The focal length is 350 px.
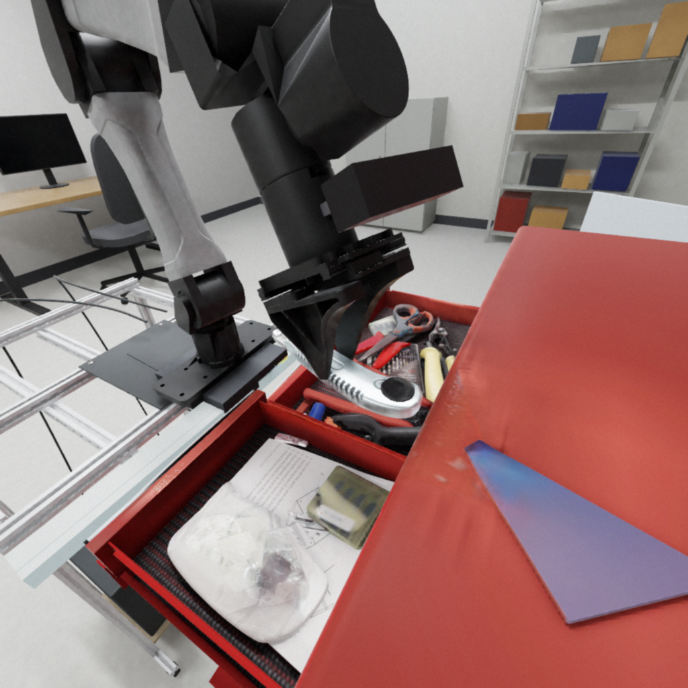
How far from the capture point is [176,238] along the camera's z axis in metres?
0.41

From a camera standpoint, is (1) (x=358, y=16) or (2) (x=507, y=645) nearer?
(2) (x=507, y=645)

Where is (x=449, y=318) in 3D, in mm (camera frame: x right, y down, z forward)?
(181, -43, 594)

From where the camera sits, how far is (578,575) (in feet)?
0.45

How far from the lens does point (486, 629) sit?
128 mm

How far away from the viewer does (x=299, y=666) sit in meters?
0.20

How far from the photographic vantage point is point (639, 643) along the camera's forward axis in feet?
0.40

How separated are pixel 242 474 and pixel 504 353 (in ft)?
0.80

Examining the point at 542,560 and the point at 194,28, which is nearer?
the point at 542,560

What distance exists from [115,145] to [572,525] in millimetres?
520

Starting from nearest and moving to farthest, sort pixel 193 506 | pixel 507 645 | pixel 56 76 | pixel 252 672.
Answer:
pixel 507 645 → pixel 252 672 → pixel 193 506 → pixel 56 76

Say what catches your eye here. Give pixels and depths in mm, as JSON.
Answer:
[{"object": "flat blue-purple wedge", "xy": [554, 521], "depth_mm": 156}, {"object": "silver box cutter", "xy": [390, 391], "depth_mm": 288}, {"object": "clear plastic bag", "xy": [216, 551], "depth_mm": 247}]

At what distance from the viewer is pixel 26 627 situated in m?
1.01

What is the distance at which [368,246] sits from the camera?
0.748 feet

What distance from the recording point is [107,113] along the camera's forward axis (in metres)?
0.36

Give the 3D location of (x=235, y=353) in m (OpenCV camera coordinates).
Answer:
(-0.161, 0.013, 0.515)

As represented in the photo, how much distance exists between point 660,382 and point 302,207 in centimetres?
26.6

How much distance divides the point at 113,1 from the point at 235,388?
1.289 ft
